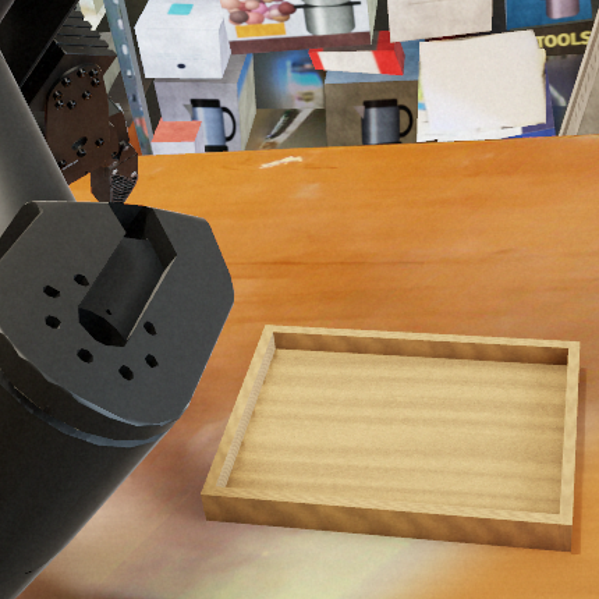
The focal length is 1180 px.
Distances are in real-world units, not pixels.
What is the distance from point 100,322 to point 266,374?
498 mm

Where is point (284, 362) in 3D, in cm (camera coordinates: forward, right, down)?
(90.3, -1.1, 4.9)

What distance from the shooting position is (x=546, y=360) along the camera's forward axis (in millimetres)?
867

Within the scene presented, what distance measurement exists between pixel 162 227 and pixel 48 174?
7.4cm

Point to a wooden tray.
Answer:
[294,509]

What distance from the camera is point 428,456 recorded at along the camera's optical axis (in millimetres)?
806

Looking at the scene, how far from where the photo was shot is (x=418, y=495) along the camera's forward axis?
778 millimetres

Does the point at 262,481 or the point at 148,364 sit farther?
the point at 262,481

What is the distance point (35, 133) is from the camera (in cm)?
51.1

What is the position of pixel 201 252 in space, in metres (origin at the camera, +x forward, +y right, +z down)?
(0.450, -0.037, -0.018)

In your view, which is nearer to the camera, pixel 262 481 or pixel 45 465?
pixel 45 465

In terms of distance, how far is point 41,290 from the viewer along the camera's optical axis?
0.377m

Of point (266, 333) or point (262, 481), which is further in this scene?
point (266, 333)

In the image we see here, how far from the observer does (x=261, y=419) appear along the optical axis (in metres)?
0.854

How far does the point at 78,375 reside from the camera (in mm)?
358

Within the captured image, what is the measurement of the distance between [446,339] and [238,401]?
163mm

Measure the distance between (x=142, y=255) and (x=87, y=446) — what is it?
98mm

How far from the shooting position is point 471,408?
2.755ft
